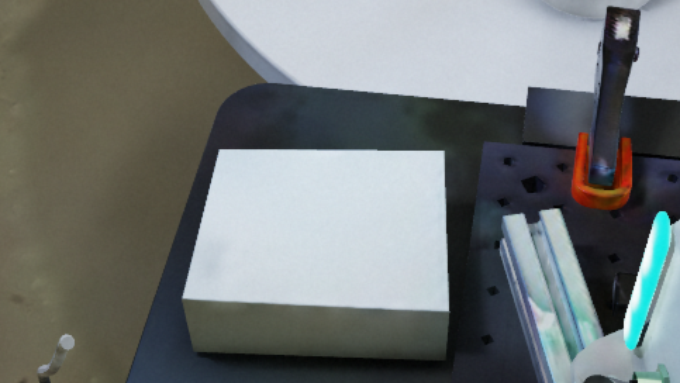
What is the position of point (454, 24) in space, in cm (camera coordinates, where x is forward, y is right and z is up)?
(82.1, 7.9, 11.6)

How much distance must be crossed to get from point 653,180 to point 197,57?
1415 millimetres

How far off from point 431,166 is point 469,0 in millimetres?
335

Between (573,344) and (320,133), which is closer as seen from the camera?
(573,344)

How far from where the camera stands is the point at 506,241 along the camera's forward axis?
0.512 metres

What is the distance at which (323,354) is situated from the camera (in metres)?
0.511

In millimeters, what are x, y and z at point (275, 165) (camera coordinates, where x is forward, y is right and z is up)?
(532, -29, 12)

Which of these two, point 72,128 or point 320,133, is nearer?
point 320,133

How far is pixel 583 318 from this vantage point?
0.476 meters

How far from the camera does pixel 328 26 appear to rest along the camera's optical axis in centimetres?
82.7

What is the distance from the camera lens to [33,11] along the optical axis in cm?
199.8

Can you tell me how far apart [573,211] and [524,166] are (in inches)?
1.36

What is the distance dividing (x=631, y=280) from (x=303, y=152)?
0.155 metres

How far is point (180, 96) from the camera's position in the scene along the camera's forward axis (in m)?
1.845

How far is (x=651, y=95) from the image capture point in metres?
0.768

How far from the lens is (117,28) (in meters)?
1.958

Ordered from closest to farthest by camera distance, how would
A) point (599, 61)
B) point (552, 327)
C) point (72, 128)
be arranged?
point (552, 327) → point (599, 61) → point (72, 128)
